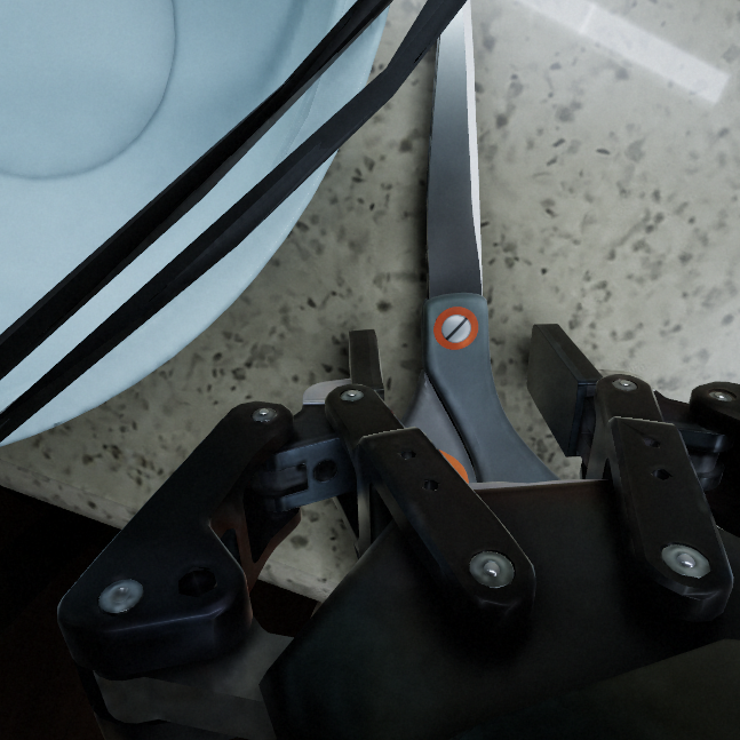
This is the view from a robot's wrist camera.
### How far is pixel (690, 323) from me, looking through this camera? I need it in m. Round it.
Around 0.18 m.

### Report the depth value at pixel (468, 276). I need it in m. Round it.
Around 0.16 m.

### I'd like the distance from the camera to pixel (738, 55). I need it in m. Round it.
Around 0.16 m.

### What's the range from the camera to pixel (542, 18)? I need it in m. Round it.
Around 0.16 m.

